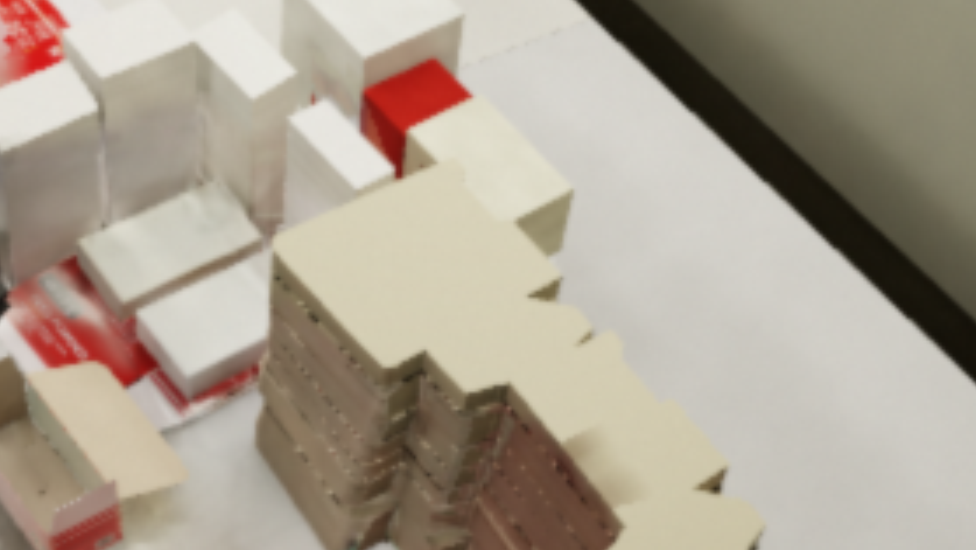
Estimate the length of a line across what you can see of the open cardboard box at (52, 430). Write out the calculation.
True size ≈ 25.3 cm
Edge pixels: (0, 361), (122, 523)
Size in pixels = √((122 − 0)² + (523 − 361)²) = 203 px
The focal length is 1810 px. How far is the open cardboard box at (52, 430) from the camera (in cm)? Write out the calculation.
Depth = focal length × true size ÷ size in pixels = 1810 × 25.3 ÷ 203 = 225.6 cm
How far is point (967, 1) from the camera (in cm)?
347.3
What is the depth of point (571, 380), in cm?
203.0
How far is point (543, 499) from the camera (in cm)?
205.3
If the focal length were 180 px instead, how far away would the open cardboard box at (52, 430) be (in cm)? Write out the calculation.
Depth = focal length × true size ÷ size in pixels = 180 × 25.3 ÷ 203 = 22.4 cm
